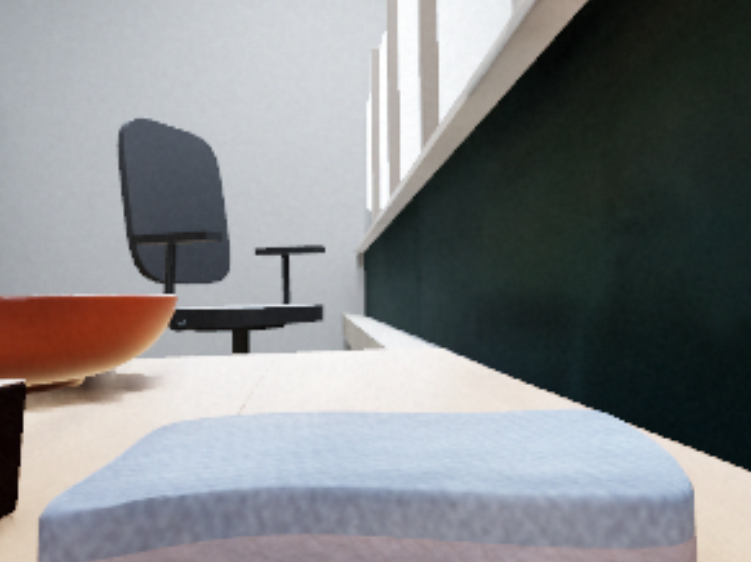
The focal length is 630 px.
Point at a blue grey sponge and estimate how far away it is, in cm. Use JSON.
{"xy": [452, 558], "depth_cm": 9.4}
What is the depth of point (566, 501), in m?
0.091
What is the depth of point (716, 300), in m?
0.418
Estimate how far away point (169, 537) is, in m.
0.094
